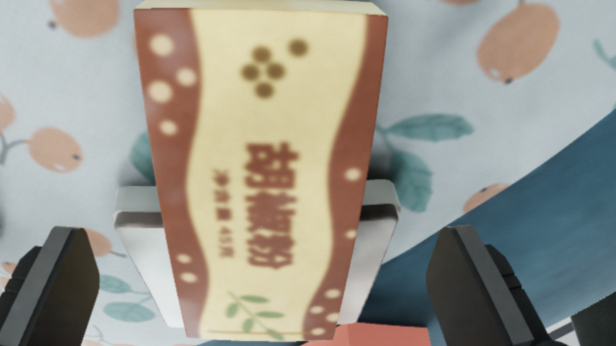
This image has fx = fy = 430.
In this image, how far are the gripper's fingertips from the surface at (x=498, y=47)? Answer in a sentence. The surface at (x=498, y=47) sits 8.8 cm from the gripper's fingertips.
Is the arm lined up on the surface at (x=234, y=281), give or take 1 cm? (yes/no) No
What advance is still needed to bring the fingertips level with the surface at (x=234, y=281)? Answer in a sentence. For the fingertips to be even with the surface at (x=234, y=281), the arm must advance 1.3 cm.
